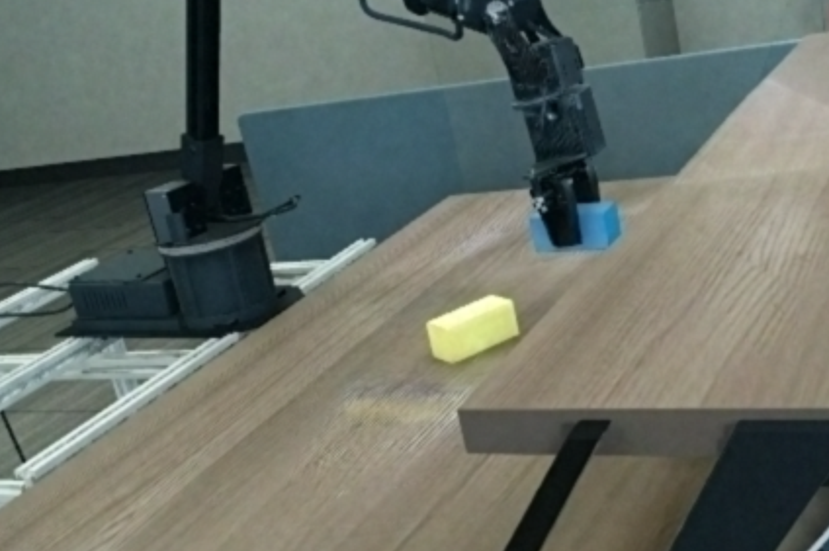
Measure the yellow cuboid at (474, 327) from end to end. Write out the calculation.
Real size ~ 6.6 cm
Edges: (432, 346), (513, 311)
Size in the image = sqrt((513 - 432)**2 + (346 - 311)**2) = 88 px
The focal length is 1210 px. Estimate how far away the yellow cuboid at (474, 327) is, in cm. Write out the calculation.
Depth = focal length * real size / size in the image = 1210 * 6.6 / 88 = 90.8 cm
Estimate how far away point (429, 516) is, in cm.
66.8
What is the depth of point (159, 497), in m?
0.76
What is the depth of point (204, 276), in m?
1.07
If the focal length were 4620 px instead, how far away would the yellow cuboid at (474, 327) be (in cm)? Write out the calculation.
Depth = focal length * real size / size in the image = 4620 * 6.6 / 88 = 346.5 cm
